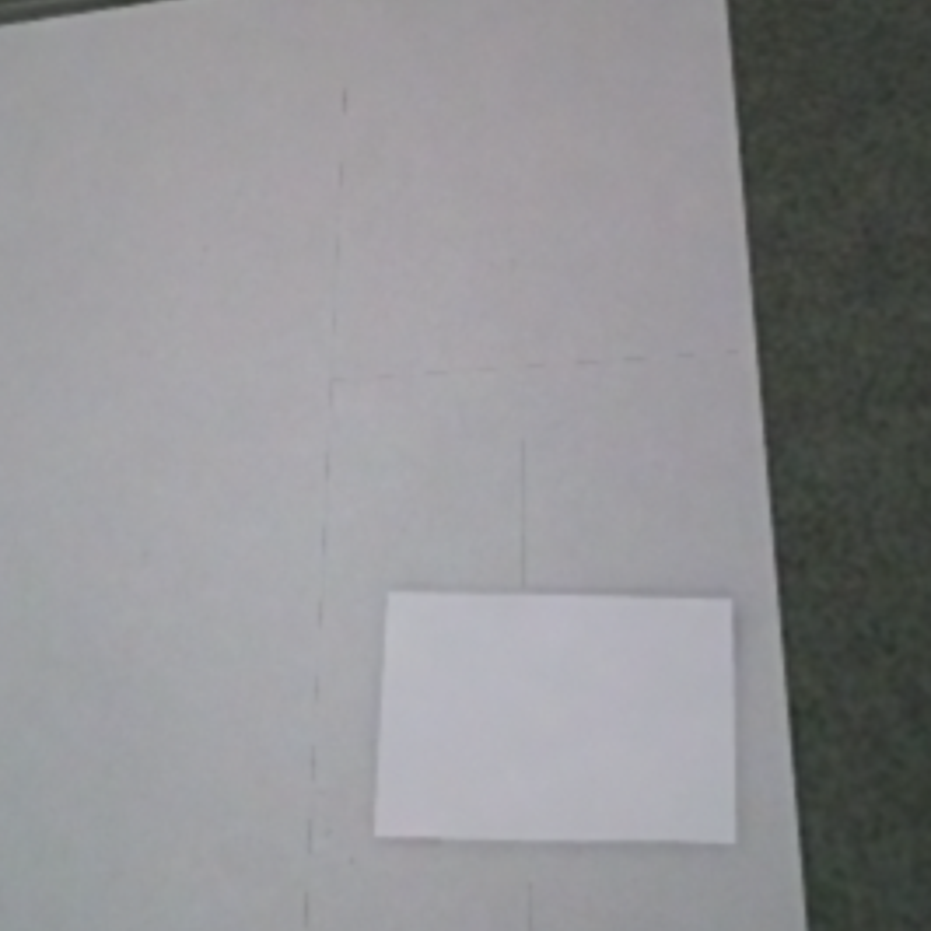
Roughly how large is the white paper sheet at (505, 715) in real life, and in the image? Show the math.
Actual size ≈ 14.5 cm
Opposite edges: (381, 714), (734, 719)
Apparent size = √((734 − 381)² + (719 − 714)²) = 353 px
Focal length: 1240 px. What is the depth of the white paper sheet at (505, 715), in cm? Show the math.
Distance = focal length × actual size ÷ apparent size = 1240 × 14.5 ÷ 353 = 50.9 cm
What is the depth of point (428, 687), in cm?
52.6
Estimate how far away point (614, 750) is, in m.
0.50
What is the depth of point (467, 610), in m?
0.53
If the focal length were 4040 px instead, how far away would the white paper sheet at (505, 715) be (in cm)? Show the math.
Distance = focal length × actual size ÷ apparent size = 4040 × 14.5 ÷ 353 = 165.9 cm
